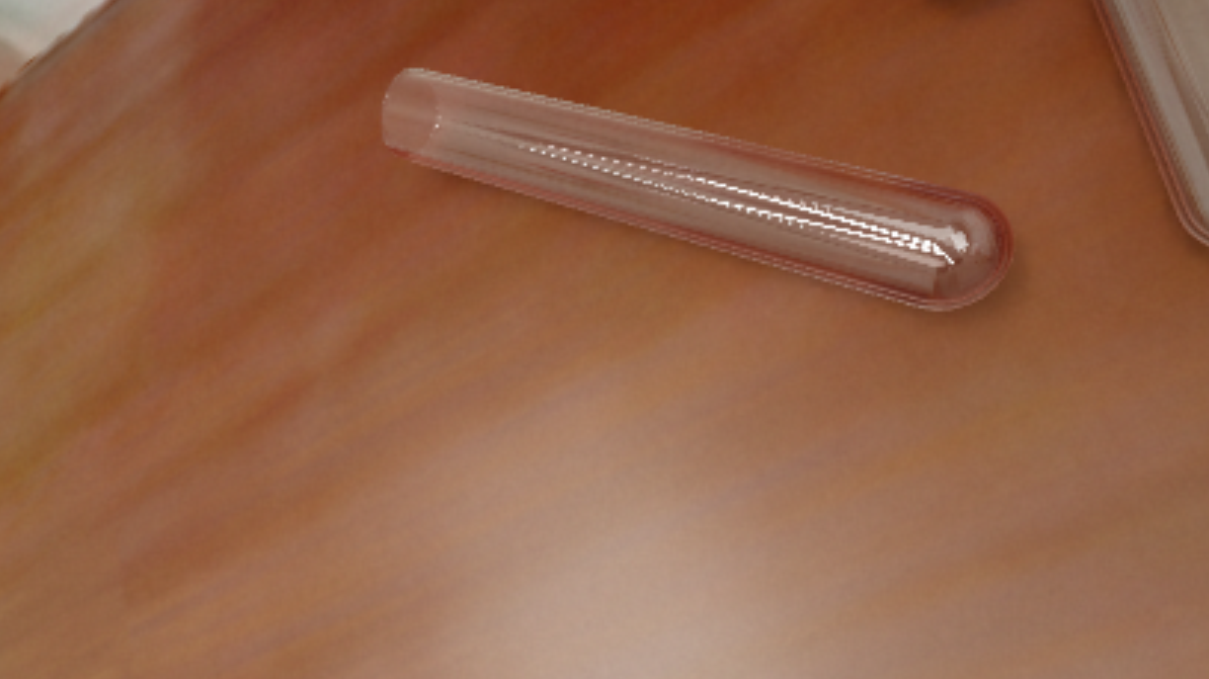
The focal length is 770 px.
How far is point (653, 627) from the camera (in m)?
0.082
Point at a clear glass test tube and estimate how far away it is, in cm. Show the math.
Location: (499, 131)
Edges: (379, 123), (1009, 263)
Span in pixels = √((1009 - 379)² + (263 - 123)²) = 645 px
Real span ≈ 7.3 cm
Depth = focal length · real span / span in pixels = 770 · 7.3 / 645 = 8.7 cm
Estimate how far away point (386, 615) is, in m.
0.096
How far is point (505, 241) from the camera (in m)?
0.102
